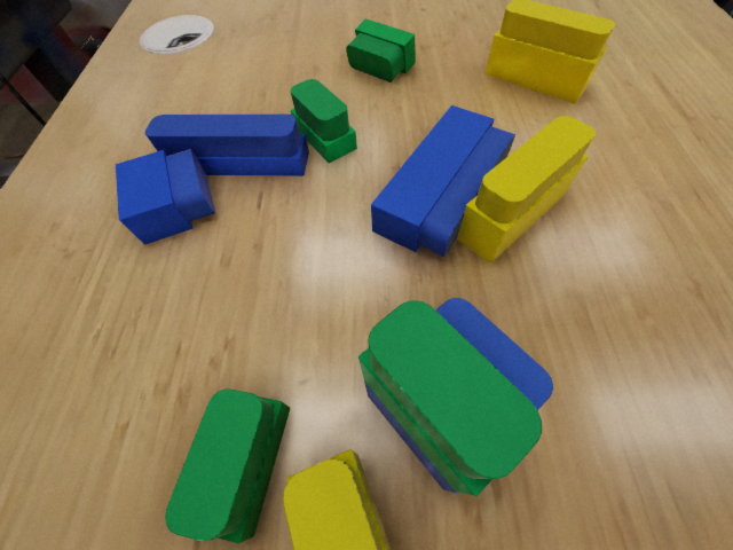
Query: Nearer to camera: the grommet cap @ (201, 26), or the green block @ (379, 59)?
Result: green block
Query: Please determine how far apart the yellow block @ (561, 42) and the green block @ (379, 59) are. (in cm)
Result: 16.5
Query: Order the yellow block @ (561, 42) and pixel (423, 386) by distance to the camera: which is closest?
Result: pixel (423, 386)
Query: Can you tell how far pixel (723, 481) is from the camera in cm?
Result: 17.6
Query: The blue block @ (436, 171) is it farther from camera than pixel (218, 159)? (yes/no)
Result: No
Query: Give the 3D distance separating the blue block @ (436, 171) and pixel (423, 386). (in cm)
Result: 18.3
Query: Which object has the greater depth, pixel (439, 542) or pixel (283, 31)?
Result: pixel (283, 31)
